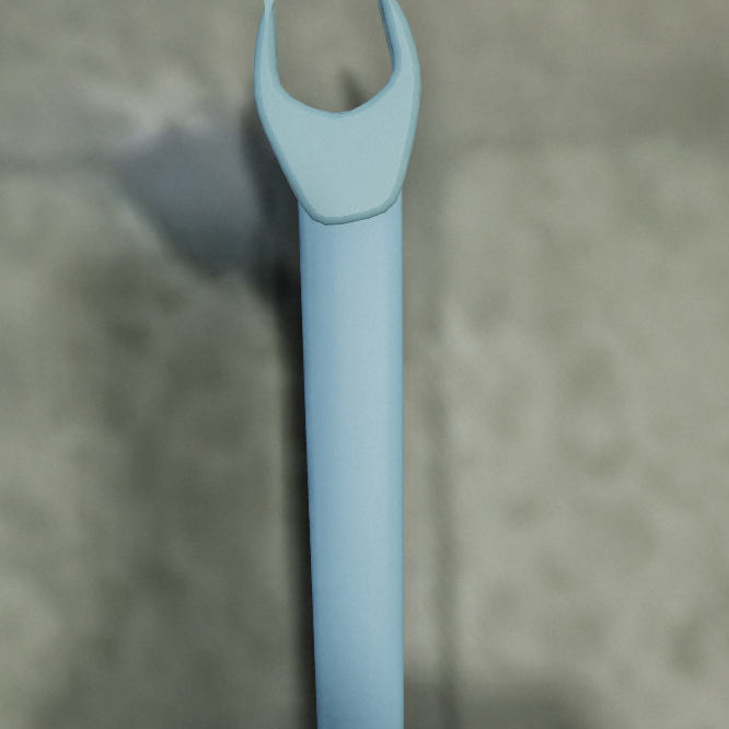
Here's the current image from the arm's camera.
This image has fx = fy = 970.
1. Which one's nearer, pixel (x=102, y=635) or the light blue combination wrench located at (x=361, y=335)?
light blue combination wrench located at (x=361, y=335)
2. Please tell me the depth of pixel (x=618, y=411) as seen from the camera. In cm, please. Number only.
12.7
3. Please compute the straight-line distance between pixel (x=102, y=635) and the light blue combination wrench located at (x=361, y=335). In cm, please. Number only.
5.9
